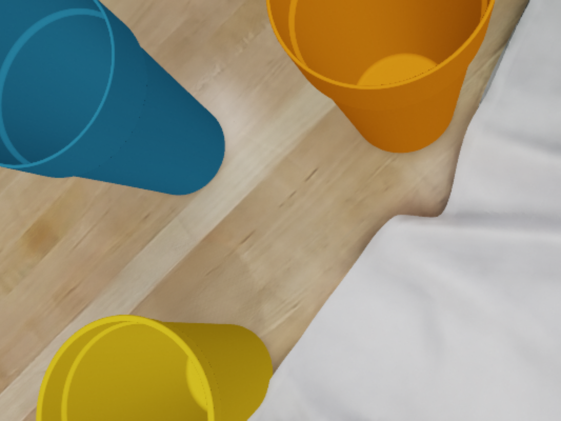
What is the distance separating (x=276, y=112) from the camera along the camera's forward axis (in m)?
0.371

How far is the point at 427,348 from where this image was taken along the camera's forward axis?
1.051 ft

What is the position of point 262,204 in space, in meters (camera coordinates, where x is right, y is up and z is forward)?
(-0.012, 0.004, 0.365)

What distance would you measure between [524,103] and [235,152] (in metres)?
0.187

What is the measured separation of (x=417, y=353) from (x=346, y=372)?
0.147ft

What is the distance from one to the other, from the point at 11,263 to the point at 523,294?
360mm

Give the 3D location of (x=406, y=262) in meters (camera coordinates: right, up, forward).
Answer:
(0.073, -0.030, 0.312)

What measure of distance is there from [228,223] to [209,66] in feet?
0.376

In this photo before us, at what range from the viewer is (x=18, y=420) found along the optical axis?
0.396 m

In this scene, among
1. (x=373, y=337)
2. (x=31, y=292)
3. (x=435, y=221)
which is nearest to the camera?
(x=435, y=221)

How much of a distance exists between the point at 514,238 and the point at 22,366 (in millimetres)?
348

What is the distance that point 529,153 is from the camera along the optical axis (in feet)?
0.956

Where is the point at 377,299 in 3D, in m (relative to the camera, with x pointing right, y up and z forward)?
(0.060, -0.055, 0.334)

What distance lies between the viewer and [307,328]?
0.344 metres

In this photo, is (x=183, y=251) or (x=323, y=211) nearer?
(x=323, y=211)

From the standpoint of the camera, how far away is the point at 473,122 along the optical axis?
311mm

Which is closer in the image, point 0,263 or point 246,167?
point 246,167

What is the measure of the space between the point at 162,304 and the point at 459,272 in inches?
7.82

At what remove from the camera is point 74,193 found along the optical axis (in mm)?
408

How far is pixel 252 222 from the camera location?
0.365m

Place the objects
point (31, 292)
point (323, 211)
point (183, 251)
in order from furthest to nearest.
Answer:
point (31, 292), point (183, 251), point (323, 211)

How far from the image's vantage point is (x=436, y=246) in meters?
0.305
